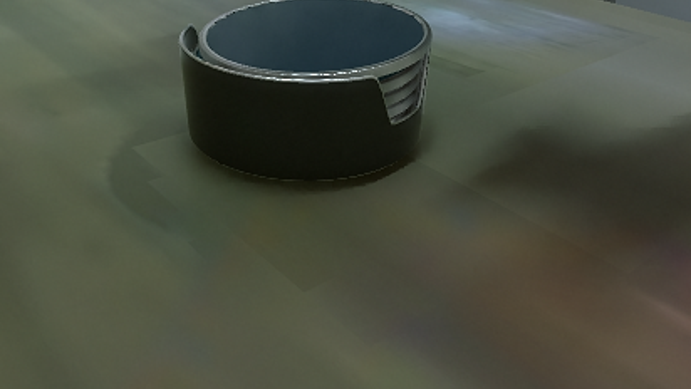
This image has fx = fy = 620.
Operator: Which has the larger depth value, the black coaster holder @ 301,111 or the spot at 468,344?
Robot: The black coaster holder @ 301,111
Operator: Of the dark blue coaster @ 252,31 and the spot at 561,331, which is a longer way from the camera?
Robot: The dark blue coaster @ 252,31
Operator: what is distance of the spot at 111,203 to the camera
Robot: 24.5 centimetres
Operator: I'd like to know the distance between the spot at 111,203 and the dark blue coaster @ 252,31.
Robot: 10.2 centimetres
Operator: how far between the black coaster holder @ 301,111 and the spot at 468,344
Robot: 11.2 centimetres
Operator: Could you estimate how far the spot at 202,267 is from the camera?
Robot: 21.3 centimetres
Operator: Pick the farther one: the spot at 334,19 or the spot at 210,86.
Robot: The spot at 334,19
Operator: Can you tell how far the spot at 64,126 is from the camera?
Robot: 30.0 centimetres
